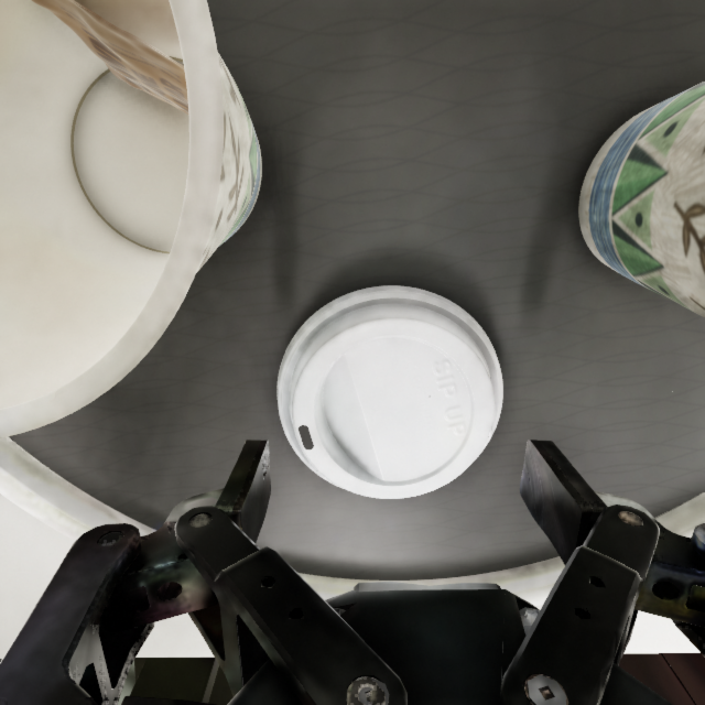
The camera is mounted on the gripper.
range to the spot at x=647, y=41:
149 millimetres
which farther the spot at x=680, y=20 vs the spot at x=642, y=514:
The spot at x=680, y=20
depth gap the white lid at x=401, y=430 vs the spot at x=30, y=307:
73 millimetres
